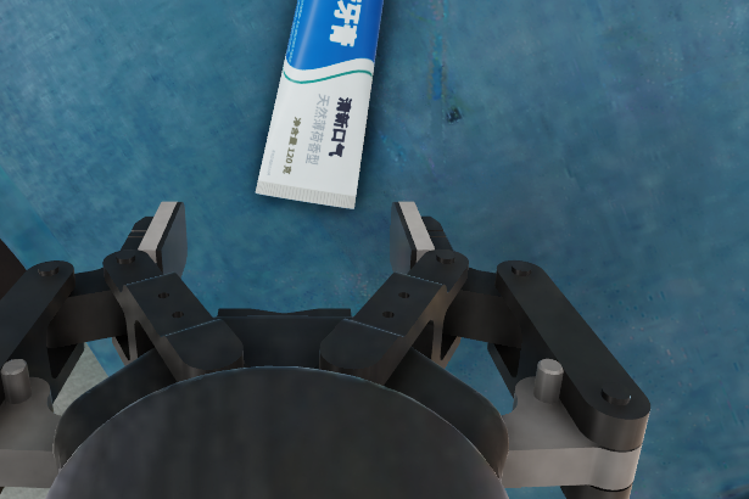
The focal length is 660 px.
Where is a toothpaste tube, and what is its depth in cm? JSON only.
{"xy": [324, 141], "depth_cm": 36.3}
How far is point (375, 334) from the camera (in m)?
0.13
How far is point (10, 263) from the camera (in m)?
0.59
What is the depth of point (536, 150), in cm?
38.0
